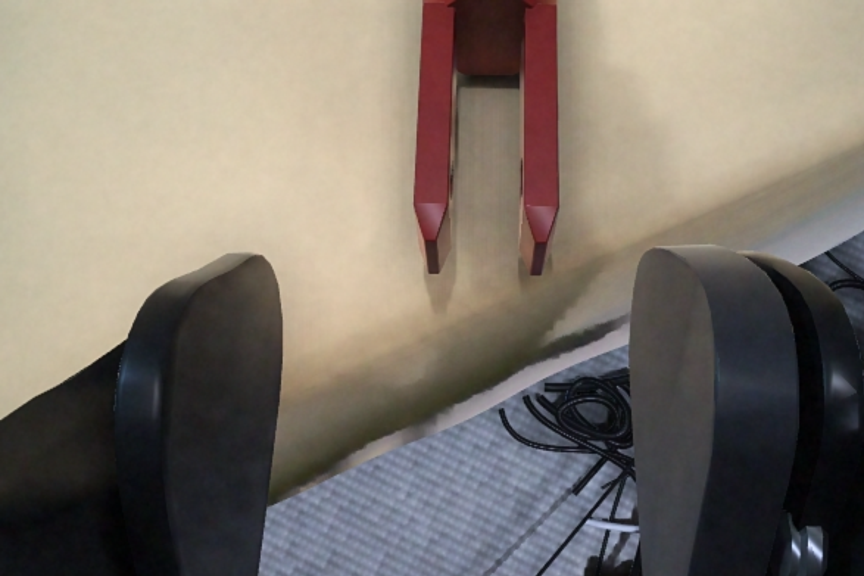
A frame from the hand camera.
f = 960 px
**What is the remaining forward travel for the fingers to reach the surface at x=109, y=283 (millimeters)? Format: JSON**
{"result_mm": 30}

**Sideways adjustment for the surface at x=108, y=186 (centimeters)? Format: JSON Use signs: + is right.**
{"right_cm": -5.9}

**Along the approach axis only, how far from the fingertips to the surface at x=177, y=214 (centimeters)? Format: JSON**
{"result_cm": 3.9}

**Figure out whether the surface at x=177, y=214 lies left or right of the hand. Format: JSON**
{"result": "left"}

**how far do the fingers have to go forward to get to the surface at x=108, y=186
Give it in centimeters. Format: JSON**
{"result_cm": 4.3}

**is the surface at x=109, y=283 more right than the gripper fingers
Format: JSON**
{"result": false}

